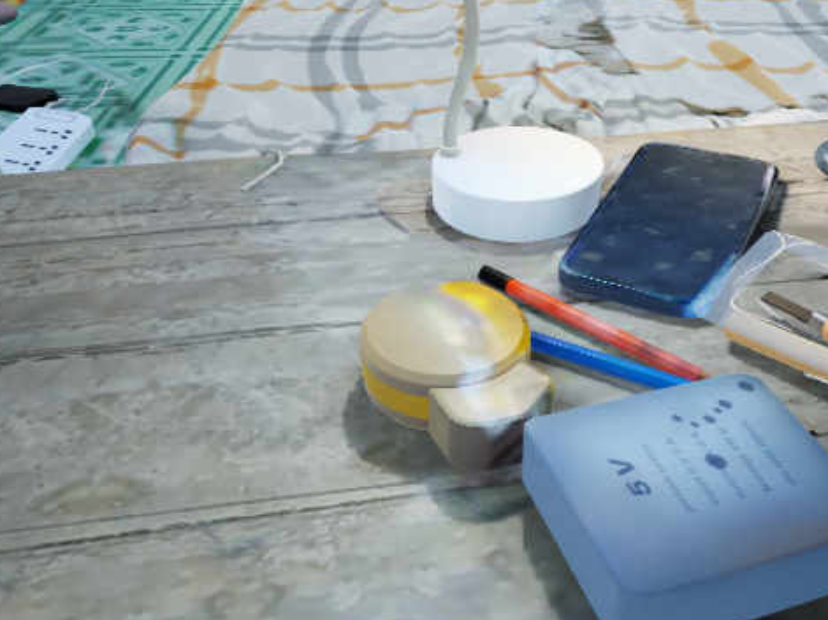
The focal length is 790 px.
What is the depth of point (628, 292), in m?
0.378
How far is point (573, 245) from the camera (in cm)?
41.2
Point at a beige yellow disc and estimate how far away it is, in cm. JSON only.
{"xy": [466, 383], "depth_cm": 29.7}
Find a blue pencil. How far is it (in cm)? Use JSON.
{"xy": [624, 367], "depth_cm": 33.3}
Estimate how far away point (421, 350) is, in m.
0.310
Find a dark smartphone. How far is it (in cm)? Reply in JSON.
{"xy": [667, 260], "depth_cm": 39.8}
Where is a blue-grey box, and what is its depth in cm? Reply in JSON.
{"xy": [739, 527], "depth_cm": 23.8}
